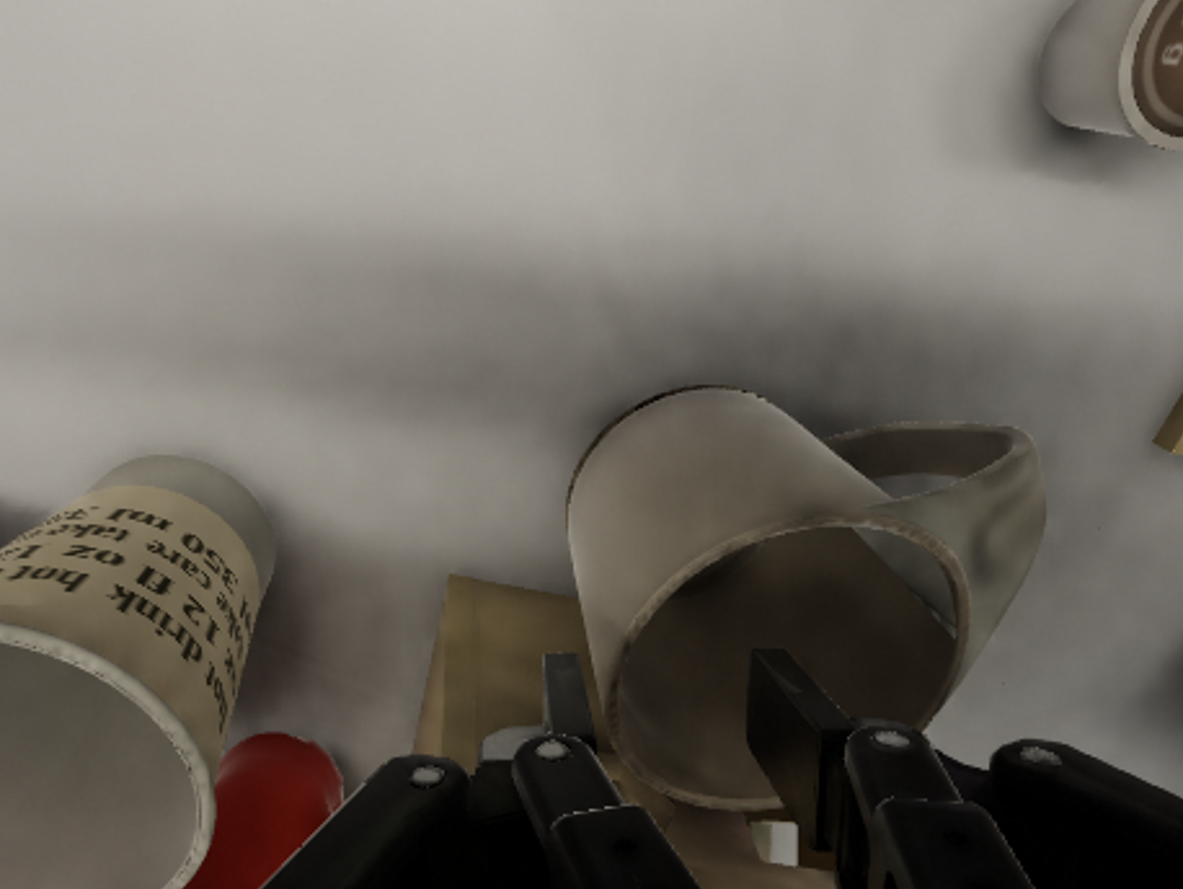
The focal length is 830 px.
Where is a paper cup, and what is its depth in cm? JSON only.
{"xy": [21, 812], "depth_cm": 21.5}
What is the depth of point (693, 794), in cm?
20.6
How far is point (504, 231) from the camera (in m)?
0.24
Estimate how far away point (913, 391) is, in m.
0.27
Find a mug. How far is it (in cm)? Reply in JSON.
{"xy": [833, 577], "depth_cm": 24.6}
